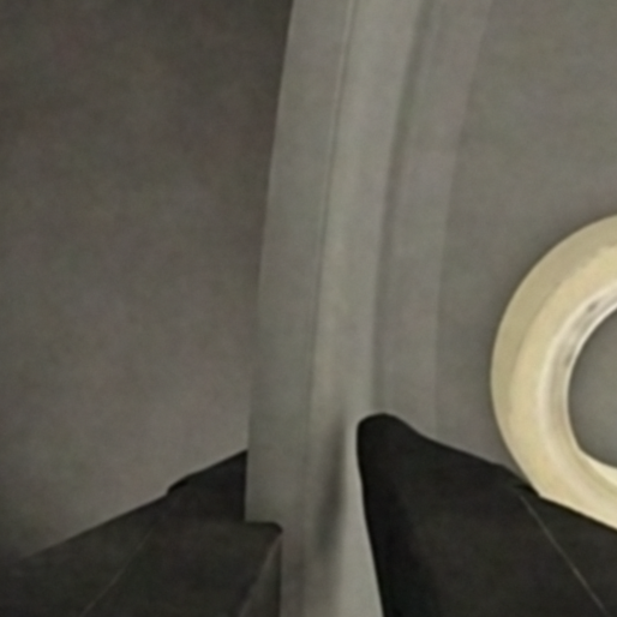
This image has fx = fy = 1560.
**For this image, determine the depth of the surface at column 77, row 53. [cm]**
Roughly 29.0 cm from the viewpoint.

**Give me the depth of the surface at column 131, row 211. [cm]**
I'd say 29.5 cm.

**Between the surface at column 346, row 600 and the surface at column 52, row 100, which is at greater depth?**
That's the surface at column 52, row 100.

**Length of the straight line joining the surface at column 519, row 502 and the surface at column 52, row 100 in cm?**
roughly 18.2 cm

**Of the surface at column 519, row 502 and the surface at column 43, row 372, which has the smaller depth?**
It's the surface at column 519, row 502.

**From the camera, how far is the surface at column 348, row 396 in cm?**
The surface at column 348, row 396 sits about 17.4 cm away.

